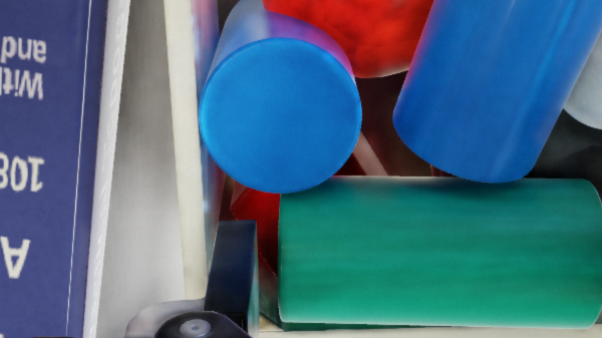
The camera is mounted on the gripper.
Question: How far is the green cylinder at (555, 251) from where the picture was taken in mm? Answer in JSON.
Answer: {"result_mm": 159}

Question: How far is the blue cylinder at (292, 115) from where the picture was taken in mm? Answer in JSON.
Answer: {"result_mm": 158}

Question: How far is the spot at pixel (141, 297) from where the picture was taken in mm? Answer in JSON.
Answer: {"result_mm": 243}

